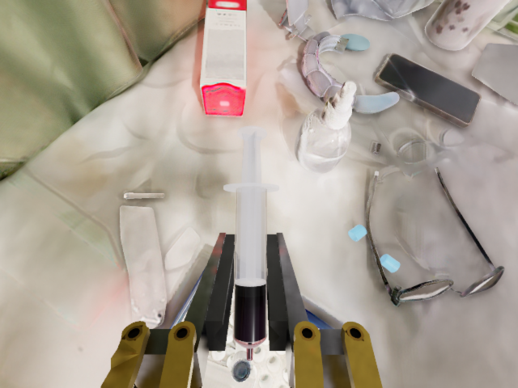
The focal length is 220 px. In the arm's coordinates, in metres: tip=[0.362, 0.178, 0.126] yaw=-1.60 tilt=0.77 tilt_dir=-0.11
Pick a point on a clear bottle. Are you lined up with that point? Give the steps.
Clear bottle: at (328, 145)
Going straight down, the gripper lands at: (247, 259)
Error right in the image ≈ 0.087 m
Error up in the image ≈ 0.119 m
Image right, in the arm's axes = (cos(yaw), sin(yaw)) = (cos(-1.60), sin(-1.60)) = (-0.029, -1.000)
Image up, in the arm's axes = (-sin(yaw), cos(yaw)) = (1.000, -0.029)
Move = error right × image right + error up × image up = 0.087 × (-0.029, -1.000) + 0.119 × (1.000, -0.029) = (0.116, -0.090) m
New position = tip + move = (0.362, 0.178) + (0.116, -0.090) = (0.478, 0.088) m
Distance to move = √(0.116² + (-0.090)²) = 0.147 m
Lined up (within 0.02 m)? 0.147 ≥ 0.02, so no
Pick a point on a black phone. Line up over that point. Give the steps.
Black phone: at (396, 73)
Going straight down, the gripper lands at: (247, 259)
Error right in the image ≈ 0.238 m
Error up in the image ≈ 0.295 m
Image right, in the arm's axes = (cos(yaw), sin(yaw)) = (cos(-1.60), sin(-1.60)) = (-0.029, -1.000)
Image up, in the arm's axes = (-sin(yaw), cos(yaw)) = (1.000, -0.029)
Move = error right × image right + error up × image up = 0.238 × (-0.029, -1.000) + 0.295 × (1.000, -0.029) = (0.288, -0.247) m
New position = tip + move = (0.362, 0.178) + (0.288, -0.247) = (0.650, -0.069) m
Distance to move = √(0.288² + (-0.247)²) = 0.379 m
Lined up before the move (within 0.02 m)? 0.379 ≥ 0.02, so no
